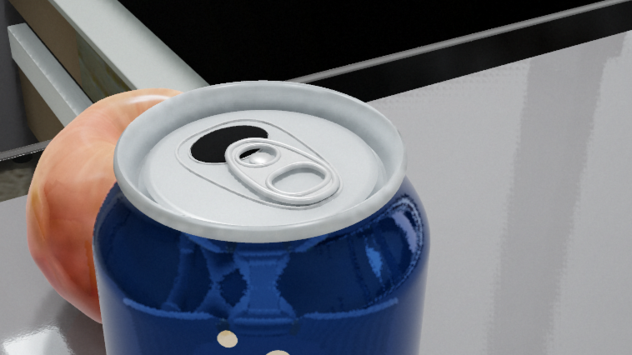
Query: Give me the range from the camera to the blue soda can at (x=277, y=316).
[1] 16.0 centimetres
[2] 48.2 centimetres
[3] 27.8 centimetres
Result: [1]
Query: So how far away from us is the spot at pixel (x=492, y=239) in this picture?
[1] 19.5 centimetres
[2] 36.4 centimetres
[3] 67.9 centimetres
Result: [2]
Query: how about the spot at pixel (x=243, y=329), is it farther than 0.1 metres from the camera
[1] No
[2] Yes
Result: [2]
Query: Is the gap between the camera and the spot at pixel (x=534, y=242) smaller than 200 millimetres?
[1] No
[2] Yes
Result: [1]
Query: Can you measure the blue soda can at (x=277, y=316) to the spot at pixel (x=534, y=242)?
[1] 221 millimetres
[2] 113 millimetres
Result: [1]
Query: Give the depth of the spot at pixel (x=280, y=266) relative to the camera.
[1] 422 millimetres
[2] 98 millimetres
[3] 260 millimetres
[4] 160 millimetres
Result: [4]
